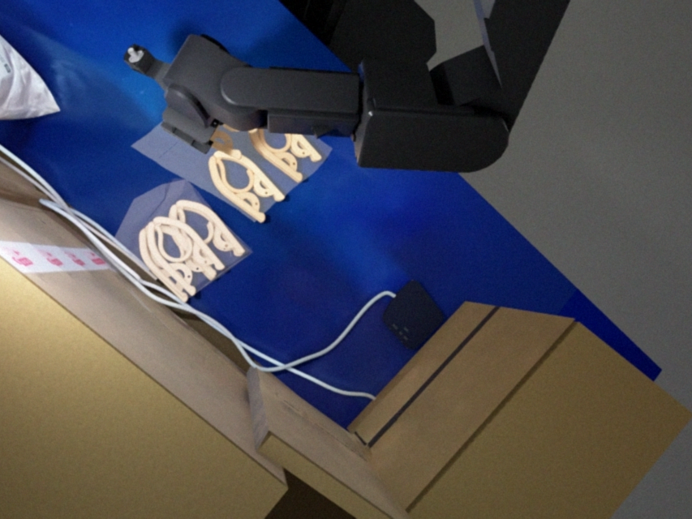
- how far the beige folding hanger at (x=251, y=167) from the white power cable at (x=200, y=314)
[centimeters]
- 24.8 centimeters.
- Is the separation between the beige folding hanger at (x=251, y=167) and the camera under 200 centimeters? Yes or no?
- Yes.
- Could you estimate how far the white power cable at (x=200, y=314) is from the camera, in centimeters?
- 80.7 centimeters.
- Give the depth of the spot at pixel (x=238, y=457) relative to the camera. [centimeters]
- 48.3 centimeters.
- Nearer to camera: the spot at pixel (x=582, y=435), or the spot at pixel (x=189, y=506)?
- The spot at pixel (x=189, y=506).
